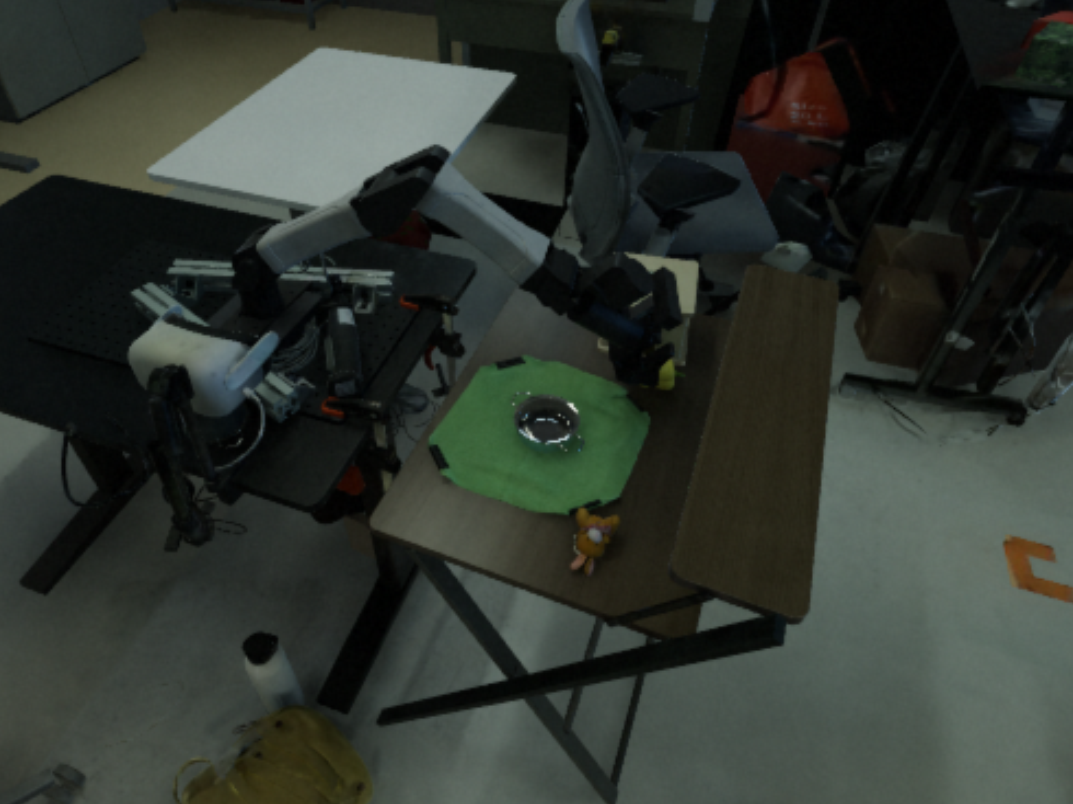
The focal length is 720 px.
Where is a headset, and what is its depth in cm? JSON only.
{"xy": [241, 366], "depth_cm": 96.1}
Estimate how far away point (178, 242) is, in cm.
143.3
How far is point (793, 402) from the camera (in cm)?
98.3
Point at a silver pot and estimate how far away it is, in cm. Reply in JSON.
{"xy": [550, 421], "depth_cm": 112.3}
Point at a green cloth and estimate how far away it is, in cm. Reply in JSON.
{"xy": [498, 463], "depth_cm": 106.3}
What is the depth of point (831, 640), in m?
1.587
